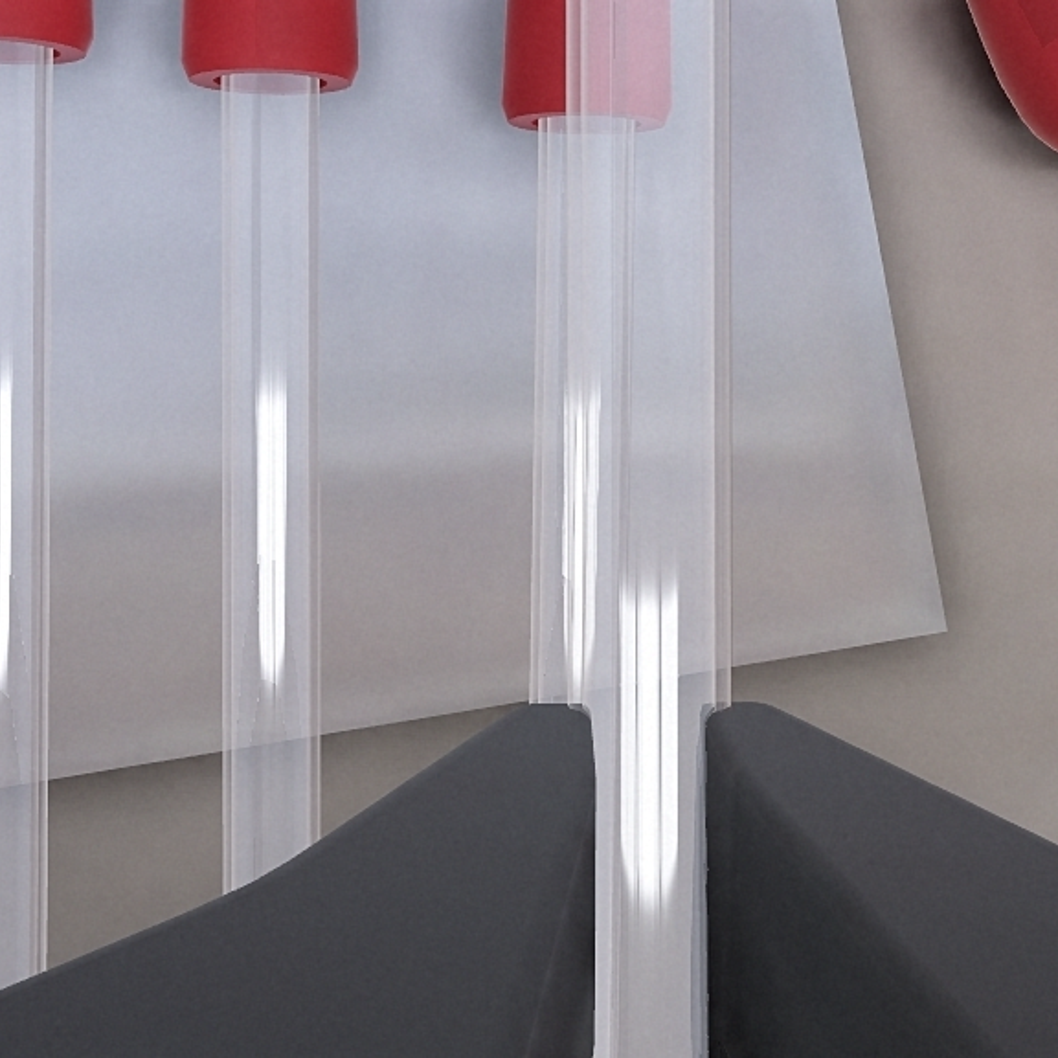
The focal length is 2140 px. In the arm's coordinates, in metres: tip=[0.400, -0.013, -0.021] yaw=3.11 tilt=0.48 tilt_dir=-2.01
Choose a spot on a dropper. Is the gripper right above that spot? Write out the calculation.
Dropper: at (8, 52)
Spot straight below the gripper: (434, 743)
Offset right in the image ≈ -0.027 m
Offset up in the image ≈ 0.041 m
Image right, in the arm's axes = (cos(yaw), sin(yaw)) = (cos(3.11), sin(3.11)) = (-1.000, 0.032)
Image up, in the arm's axes = (-sin(yaw), cos(yaw)) = (-0.032, -1.000)
Move = offset right · image right + offset up · image up = -0.027 · (-1.000, 0.032) + 0.041 · (-0.032, -1.000) = (0.026, -0.042) m
New position = tip + move = (0.400, -0.013) + (0.026, -0.042) = (0.426, -0.055) m
Length of the move = √(0.026² + (-0.042)²) = 0.049 m
Lined up (within 0.02 m)? 0.049 ≥ 0.02, so no
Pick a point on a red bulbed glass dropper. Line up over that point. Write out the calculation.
Red bulbed glass dropper: at (278, 478)
Spot straight below the gripper: (434, 743)
Offset right in the image ≈ -0.012 m
Offset up in the image ≈ 0.017 m
Image right, in the arm's axes = (cos(yaw), sin(yaw)) = (cos(3.11), sin(3.11)) = (-1.000, 0.032)
Image up, in the arm's axes = (-sin(yaw), cos(yaw)) = (-0.032, -1.000)
Move = offset right · image right + offset up · image up = -0.012 · (-1.000, 0.032) + 0.017 · (-0.032, -1.000) = (0.011, -0.017) m
New position = tip + move = (0.400, -0.013) + (0.011, -0.017) = (0.411, -0.030) m
Length of the move = √(0.011² + (-0.017)²) = 0.02025 m
Lined up before moving (within 0.02 m)? 0.02025 ≥ 0.02, so no
